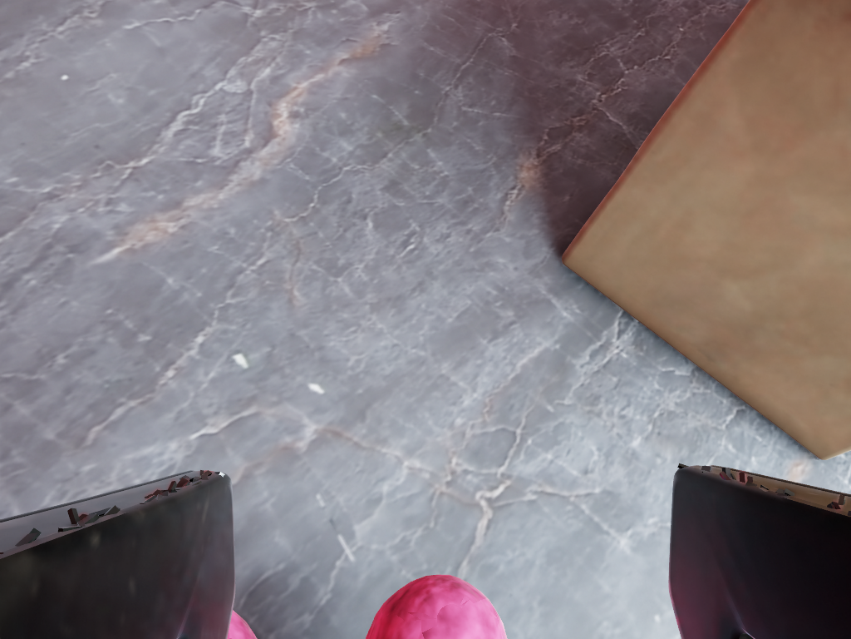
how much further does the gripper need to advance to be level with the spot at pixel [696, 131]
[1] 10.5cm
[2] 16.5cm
[2]
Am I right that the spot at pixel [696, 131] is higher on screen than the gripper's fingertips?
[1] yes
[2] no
[1]
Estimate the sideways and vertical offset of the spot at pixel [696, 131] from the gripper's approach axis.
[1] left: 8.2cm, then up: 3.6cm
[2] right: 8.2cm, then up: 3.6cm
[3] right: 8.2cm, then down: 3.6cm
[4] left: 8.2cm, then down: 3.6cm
[2]
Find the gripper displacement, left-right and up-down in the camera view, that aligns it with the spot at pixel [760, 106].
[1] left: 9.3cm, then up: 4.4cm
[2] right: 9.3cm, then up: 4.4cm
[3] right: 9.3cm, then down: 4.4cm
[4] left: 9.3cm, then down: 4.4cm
[2]
